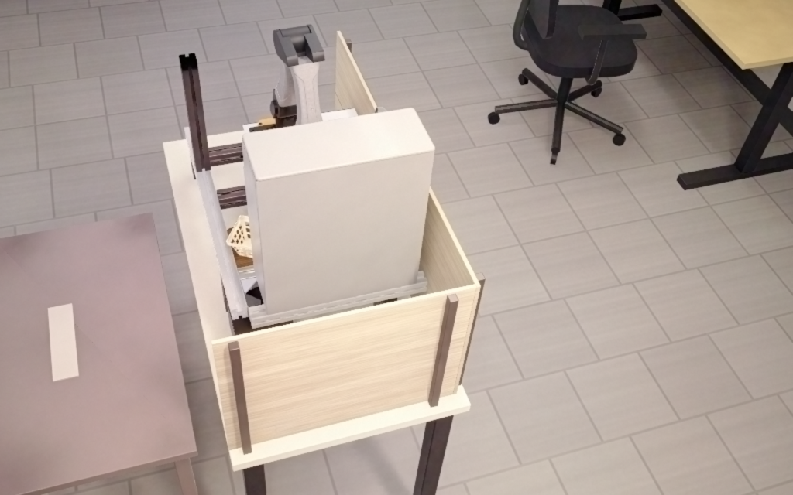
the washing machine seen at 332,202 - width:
0.39 m
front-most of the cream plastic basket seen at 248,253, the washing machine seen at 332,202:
The washing machine
